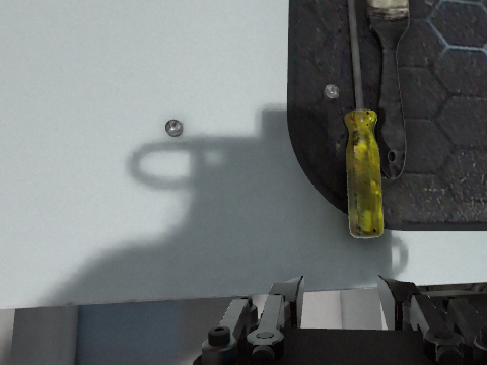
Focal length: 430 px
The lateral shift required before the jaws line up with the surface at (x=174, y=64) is 4 inches to the left.
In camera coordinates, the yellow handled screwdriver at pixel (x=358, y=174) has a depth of 11 inches.
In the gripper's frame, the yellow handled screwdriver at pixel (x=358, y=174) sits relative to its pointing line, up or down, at 2 inches up.
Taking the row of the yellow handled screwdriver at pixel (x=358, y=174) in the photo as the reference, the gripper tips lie below it.
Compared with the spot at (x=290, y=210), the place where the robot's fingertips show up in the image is lower.
